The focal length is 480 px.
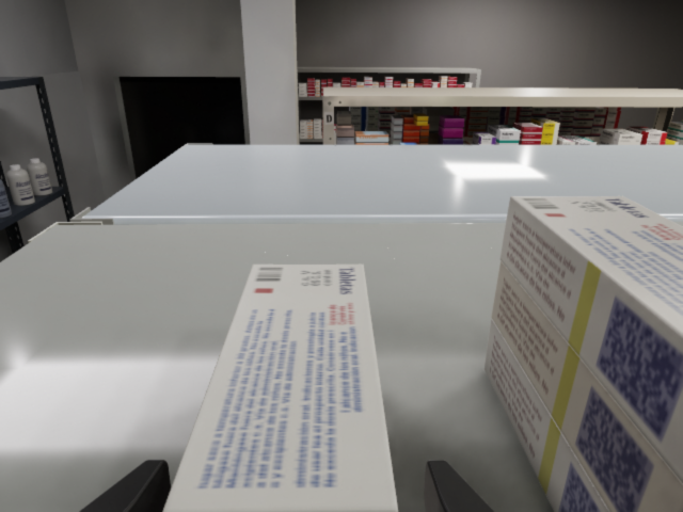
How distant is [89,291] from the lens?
27.3 centimetres

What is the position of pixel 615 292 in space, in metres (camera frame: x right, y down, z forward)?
(0.064, 0.009, 0.114)

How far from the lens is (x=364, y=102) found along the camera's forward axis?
4.501 feet

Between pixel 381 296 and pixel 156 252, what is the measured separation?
0.159m

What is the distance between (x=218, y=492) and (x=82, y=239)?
0.309 meters

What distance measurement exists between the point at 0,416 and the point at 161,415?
6.0 cm

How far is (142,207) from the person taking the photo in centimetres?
41.5

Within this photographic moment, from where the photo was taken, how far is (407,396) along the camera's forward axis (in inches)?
7.62

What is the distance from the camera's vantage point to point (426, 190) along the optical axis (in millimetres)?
470

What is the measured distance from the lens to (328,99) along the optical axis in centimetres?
136.3

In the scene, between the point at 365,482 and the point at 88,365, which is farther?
the point at 88,365

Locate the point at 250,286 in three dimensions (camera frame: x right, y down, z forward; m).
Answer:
(-0.032, 0.011, 0.167)

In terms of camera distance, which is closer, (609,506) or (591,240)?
(609,506)

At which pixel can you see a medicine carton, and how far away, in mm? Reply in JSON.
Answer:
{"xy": [632, 459], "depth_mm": 108}

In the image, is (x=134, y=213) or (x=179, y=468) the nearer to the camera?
(x=179, y=468)

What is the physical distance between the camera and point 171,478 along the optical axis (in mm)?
156

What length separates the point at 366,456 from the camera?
0.099 meters

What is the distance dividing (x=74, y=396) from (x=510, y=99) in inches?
55.86
